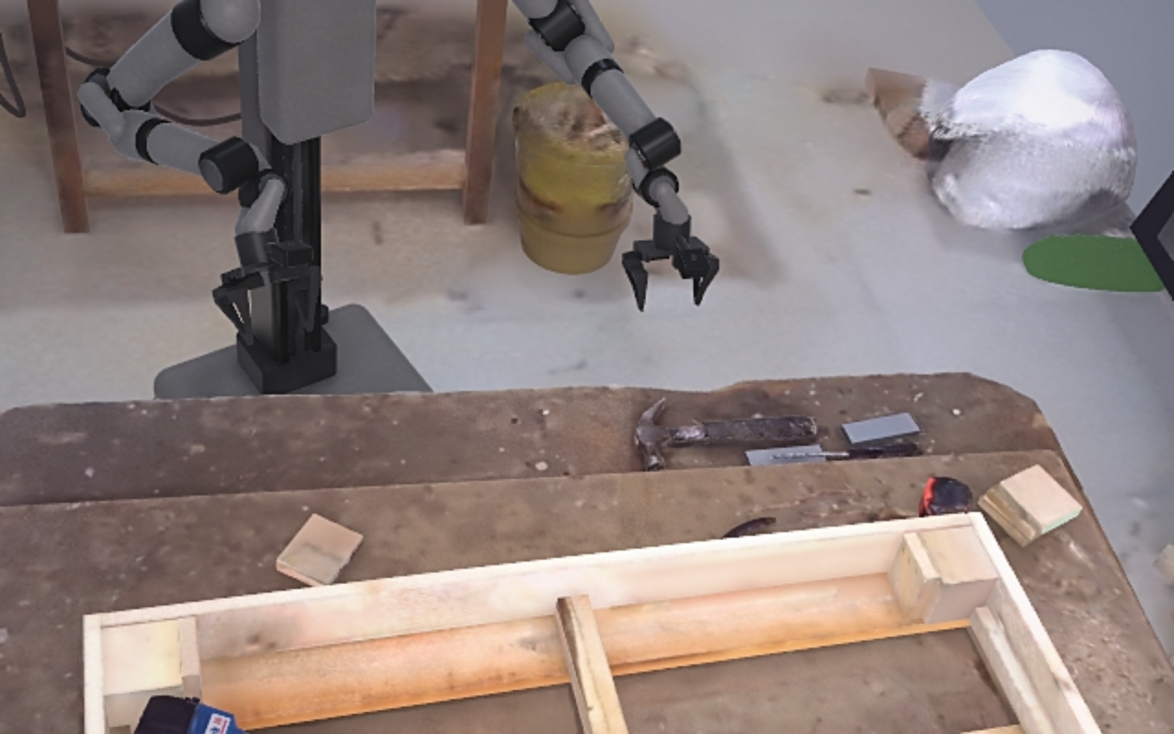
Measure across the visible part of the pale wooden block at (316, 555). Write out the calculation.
Actual size ≈ 8.7 cm
Opposite edges: (299, 579), (340, 524)
Apparent size = √((340 - 299)² + (579 - 524)²) = 69 px
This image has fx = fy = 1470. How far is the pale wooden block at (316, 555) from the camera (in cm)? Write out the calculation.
Distance from the camera = focal length × actual size / apparent size = 1470 × 8.7 / 69 = 185.3 cm
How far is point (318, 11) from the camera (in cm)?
217.2
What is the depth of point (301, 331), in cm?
277.0
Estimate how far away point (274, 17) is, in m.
2.153
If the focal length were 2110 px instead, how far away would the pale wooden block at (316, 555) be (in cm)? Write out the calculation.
Distance from the camera = focal length × actual size / apparent size = 2110 × 8.7 / 69 = 266.0 cm
